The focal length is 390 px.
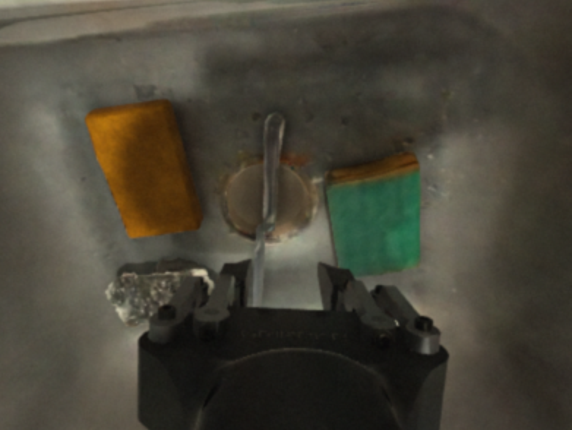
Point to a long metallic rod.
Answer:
[272,144]

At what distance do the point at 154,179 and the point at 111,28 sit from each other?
0.11m

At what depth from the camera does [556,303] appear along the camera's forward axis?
257 millimetres

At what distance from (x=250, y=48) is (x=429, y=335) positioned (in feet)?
0.74

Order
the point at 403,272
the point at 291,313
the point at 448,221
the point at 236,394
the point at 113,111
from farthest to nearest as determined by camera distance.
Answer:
the point at 403,272, the point at 448,221, the point at 113,111, the point at 291,313, the point at 236,394

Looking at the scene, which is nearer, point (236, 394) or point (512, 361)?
point (236, 394)

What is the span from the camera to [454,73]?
27.9cm

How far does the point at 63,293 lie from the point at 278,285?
19.2 centimetres

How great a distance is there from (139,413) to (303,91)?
0.770ft

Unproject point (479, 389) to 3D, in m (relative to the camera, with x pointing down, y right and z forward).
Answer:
(0.149, 0.166, 0.348)

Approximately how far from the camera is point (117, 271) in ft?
1.24

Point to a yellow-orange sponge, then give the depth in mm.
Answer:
(132,161), 298 mm

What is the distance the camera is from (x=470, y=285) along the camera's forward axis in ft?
1.19

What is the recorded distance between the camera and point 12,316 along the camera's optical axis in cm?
29.3

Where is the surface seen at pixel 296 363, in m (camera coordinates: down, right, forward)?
(0.032, 0.002, 0.087)

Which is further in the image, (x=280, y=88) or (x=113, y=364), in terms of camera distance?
(x=113, y=364)

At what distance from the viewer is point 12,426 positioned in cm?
29.4

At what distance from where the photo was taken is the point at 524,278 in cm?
28.7

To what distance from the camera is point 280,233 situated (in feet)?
1.20
